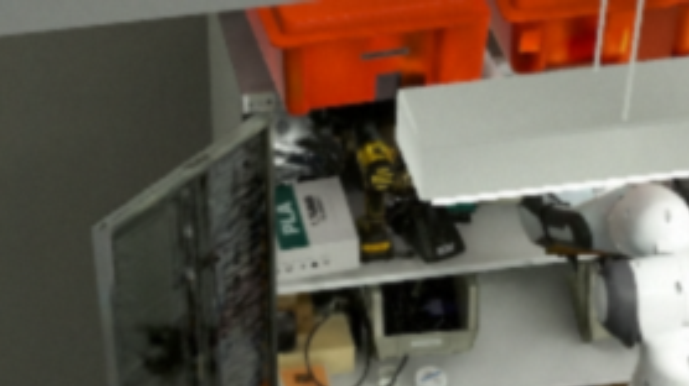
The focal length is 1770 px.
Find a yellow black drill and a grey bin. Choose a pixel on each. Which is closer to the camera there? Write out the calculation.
Yellow black drill: pixel (375, 174), depth ≈ 313.2 cm
Grey bin: pixel (377, 340), depth ≈ 348.6 cm
Depths: 313.2 < 348.6
Closer: yellow black drill
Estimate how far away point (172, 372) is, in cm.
306.7
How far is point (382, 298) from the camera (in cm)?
363.1
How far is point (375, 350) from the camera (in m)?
3.579
